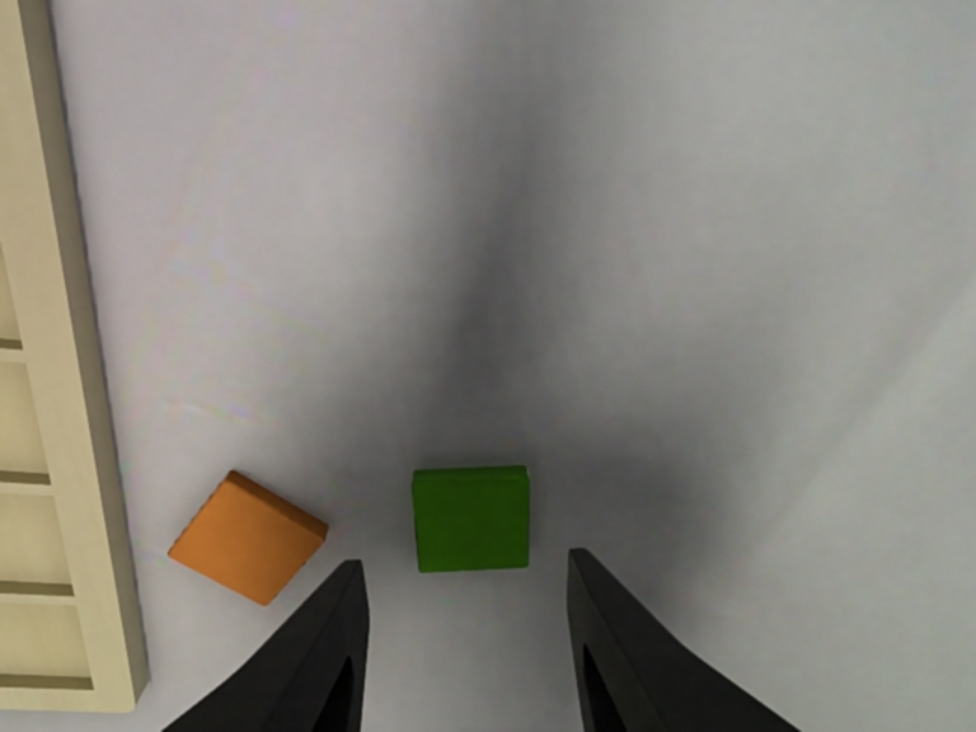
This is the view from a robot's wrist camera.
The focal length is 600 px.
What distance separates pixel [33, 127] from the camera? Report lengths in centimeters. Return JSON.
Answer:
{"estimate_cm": 9.4}
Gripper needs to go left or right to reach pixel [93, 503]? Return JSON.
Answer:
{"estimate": "left"}
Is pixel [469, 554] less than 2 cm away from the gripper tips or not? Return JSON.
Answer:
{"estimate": false}
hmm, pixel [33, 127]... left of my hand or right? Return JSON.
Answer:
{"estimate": "left"}
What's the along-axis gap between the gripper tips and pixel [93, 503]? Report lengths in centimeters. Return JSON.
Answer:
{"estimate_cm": 2.3}
